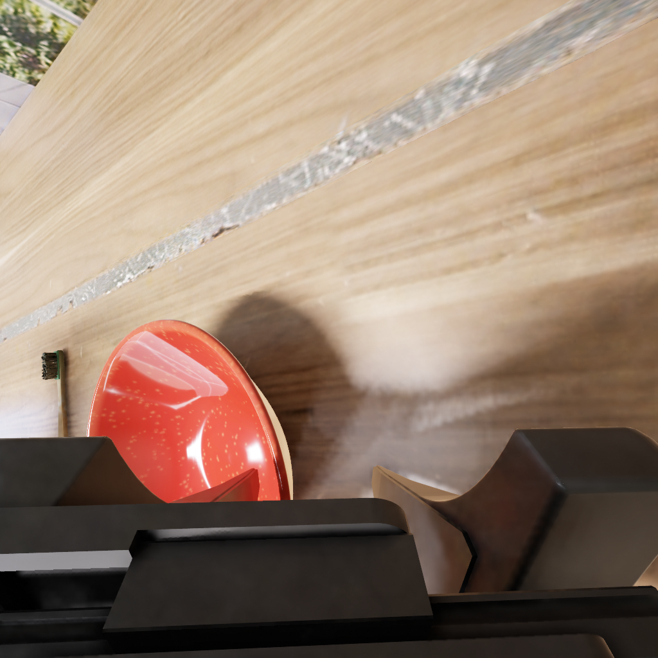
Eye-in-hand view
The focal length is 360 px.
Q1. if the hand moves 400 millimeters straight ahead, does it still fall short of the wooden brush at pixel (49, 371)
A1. no

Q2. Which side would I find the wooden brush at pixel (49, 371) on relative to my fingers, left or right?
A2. My answer: left.

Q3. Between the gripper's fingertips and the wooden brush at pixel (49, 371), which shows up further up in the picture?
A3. The wooden brush at pixel (49, 371) is further up in the picture.

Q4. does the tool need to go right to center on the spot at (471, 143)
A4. yes

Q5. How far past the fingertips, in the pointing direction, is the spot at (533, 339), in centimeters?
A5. About 1.0 centimeters along the axis.

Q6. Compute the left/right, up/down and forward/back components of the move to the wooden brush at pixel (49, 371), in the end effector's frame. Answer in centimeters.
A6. Go 26.3 centimeters to the left, 7.6 centimeters down and 19.4 centimeters forward.

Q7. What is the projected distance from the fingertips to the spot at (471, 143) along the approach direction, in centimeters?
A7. About 6.2 centimeters along the axis.

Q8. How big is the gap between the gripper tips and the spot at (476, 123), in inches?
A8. 6.5 inches from the fingertips.

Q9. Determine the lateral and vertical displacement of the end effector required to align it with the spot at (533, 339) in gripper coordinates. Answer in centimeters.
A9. To line the gripper up with the spot at (533, 339) in its own frame, it should move 8.5 centimeters to the right and 6.1 centimeters up.

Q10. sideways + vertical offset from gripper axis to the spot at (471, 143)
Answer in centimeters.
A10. In gripper coordinates, pointing the fingers straight at the spot at (471, 143) calls for a shift of 6.9 centimeters to the right and 12.7 centimeters up.

